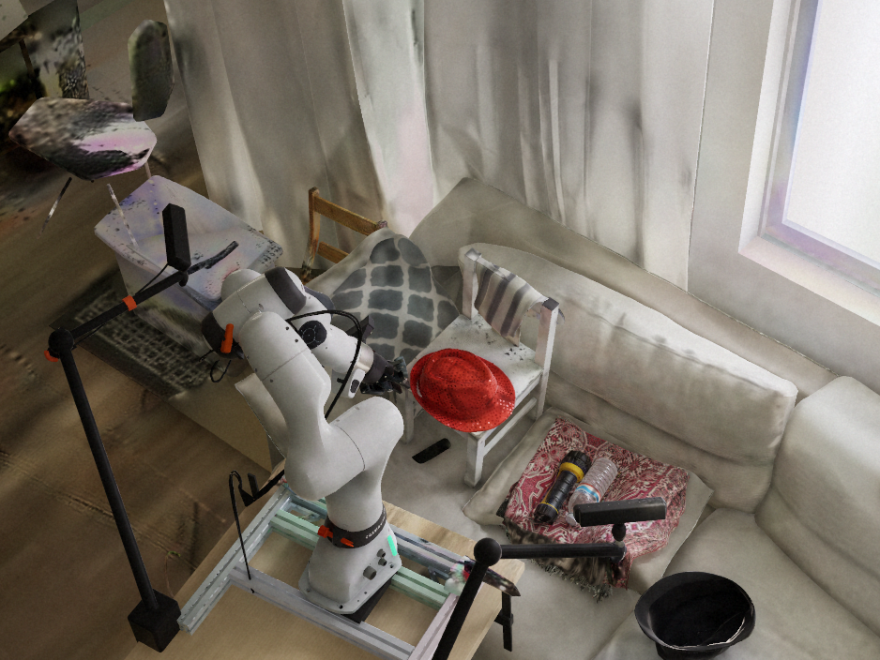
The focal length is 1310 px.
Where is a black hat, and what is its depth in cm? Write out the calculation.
Pixel: (682, 624)
Endpoints: (672, 574), (719, 654)
Size in pixels = √((719 − 672)² + (654 − 574)²) = 93 px
Actual size ≈ 19.6 cm
Distance from the camera = focal length × actual size / size in pixels = 1310 × 19.6 / 93 = 276.1 cm
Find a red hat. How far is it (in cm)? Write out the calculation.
Pixel: (458, 379)
Endpoints: (413, 366), (510, 414)
Size in pixels = √((510 − 413)² + (414 − 366)²) = 108 px
Actual size ≈ 26.8 cm
Distance from the camera = focal length × actual size / size in pixels = 1310 × 26.8 / 108 = 325.1 cm
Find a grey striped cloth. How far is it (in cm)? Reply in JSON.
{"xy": [509, 312], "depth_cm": 309.8}
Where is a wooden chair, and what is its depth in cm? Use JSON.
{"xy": [355, 220], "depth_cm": 370.4}
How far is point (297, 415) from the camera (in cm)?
243.3
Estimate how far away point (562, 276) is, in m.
3.31
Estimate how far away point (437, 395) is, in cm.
311.4
